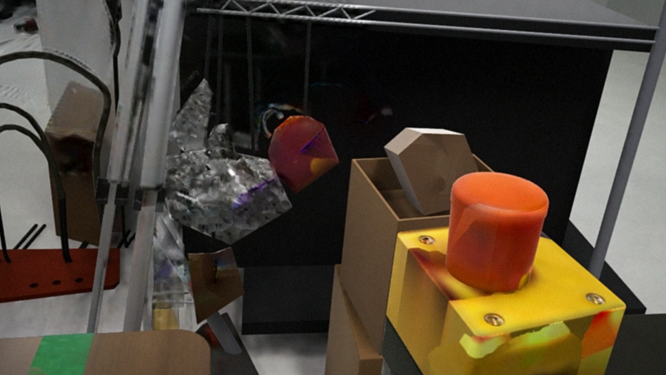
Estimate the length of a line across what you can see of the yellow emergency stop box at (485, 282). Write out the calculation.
True span ≈ 8.7 cm
Edge pixels: (391, 282), (600, 282)
Span in pixels = 600 - 391 = 209 px
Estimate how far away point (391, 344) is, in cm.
28.6
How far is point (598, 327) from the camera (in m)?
0.241
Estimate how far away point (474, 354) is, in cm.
22.0
